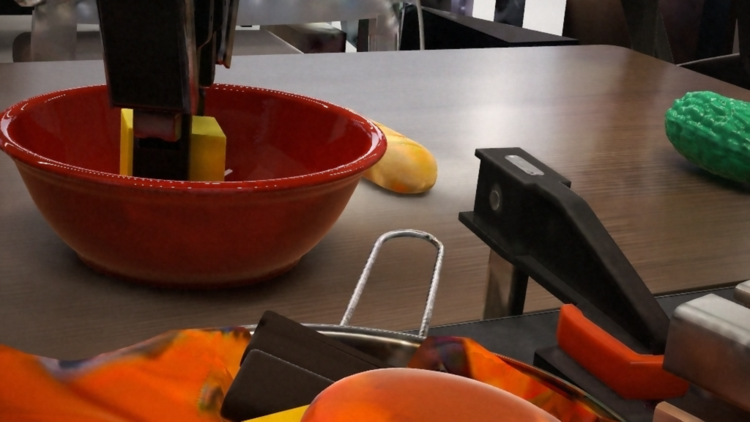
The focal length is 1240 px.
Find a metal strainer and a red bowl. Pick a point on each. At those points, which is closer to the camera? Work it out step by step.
Metal strainer: at (393, 354), depth ≈ 30.2 cm
Red bowl: at (322, 156), depth ≈ 55.5 cm
Comparison: 30.2 < 55.5
Answer: metal strainer
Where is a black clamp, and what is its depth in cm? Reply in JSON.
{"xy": [509, 198], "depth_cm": 37.2}
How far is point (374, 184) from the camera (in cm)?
62.8
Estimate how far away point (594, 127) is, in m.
0.771
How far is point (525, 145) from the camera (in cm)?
72.0
